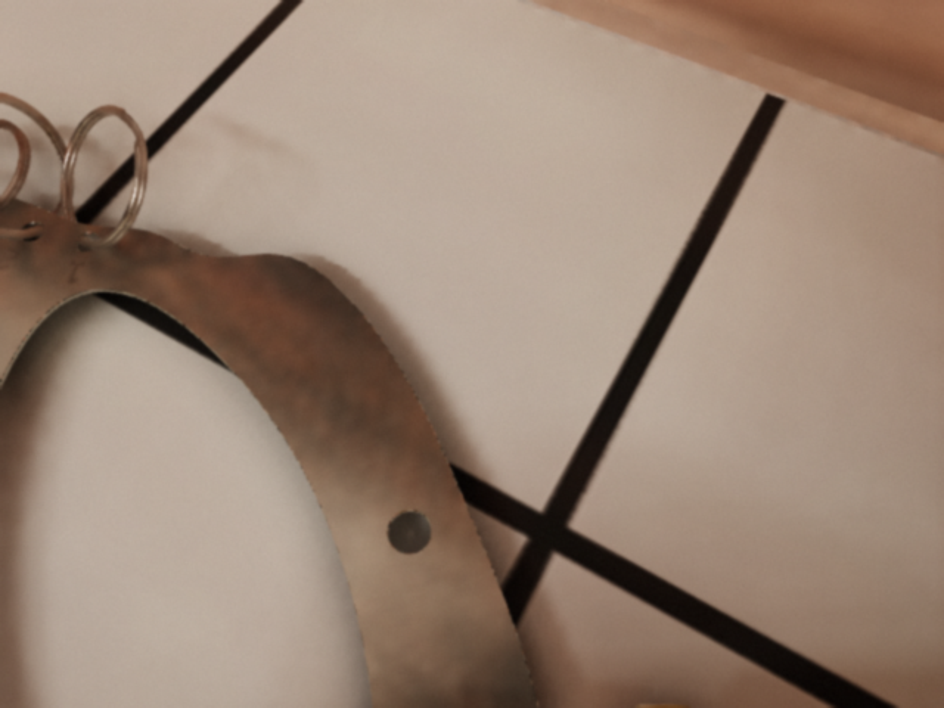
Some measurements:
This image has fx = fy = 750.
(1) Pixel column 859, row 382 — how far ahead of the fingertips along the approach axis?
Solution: about 0.039 meters
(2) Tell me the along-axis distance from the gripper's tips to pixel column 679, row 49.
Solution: about 0.121 meters
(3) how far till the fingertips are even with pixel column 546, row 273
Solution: about 0.055 meters
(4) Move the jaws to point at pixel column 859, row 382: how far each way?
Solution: 0.060 meters right, then 0.031 meters up
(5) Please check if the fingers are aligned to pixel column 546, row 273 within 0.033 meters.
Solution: no
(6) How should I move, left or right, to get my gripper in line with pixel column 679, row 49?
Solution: right
